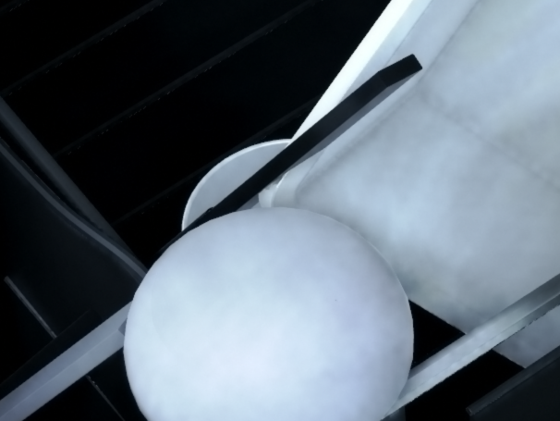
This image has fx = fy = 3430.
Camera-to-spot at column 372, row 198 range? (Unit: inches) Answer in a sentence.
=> Seen from the camera, the spot at column 372, row 198 lies at a depth of 23.6 inches.
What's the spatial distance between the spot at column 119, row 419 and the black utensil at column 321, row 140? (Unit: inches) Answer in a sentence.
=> Measured point to point, the spot at column 119, row 419 and the black utensil at column 321, row 140 are 4.1 inches apart.
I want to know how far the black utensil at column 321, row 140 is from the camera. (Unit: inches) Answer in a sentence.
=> The black utensil at column 321, row 140 has a depth from the camera of 22.3 inches.
